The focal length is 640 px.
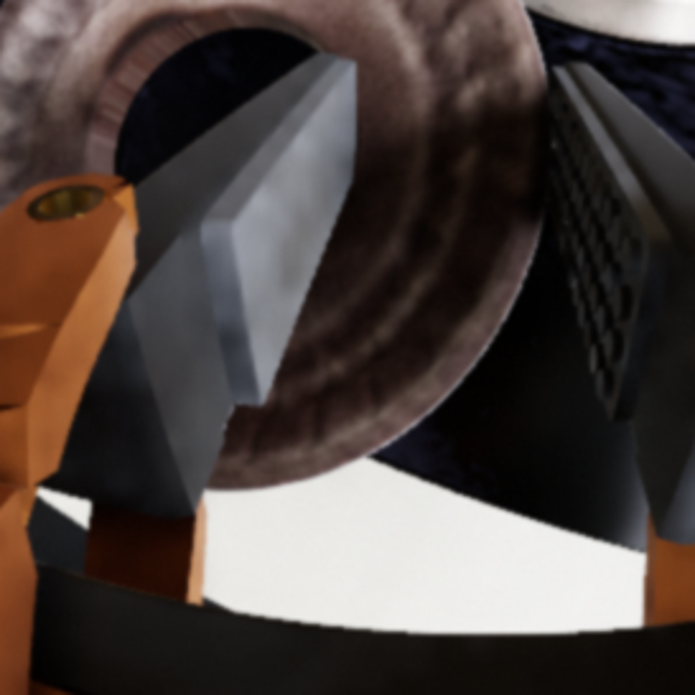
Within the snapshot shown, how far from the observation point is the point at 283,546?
185mm

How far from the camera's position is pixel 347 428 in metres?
0.099

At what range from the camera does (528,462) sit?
165 mm

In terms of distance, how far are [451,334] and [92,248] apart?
0.066 meters

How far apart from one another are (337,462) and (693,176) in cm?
6.8

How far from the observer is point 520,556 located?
0.174 meters

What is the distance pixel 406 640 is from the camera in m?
0.022

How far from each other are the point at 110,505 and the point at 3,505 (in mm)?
34

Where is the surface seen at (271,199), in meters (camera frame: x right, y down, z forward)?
(-0.007, -0.014, 0.060)

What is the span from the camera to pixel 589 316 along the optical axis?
2.59 inches

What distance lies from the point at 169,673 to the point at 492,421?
0.150 metres

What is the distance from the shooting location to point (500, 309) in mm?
93

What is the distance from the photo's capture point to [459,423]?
166 millimetres

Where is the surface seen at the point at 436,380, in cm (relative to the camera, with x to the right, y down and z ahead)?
(1.3, 0.5, 9.5)

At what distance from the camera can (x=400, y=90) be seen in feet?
0.331

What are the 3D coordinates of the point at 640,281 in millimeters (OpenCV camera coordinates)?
(24, -5, 48)
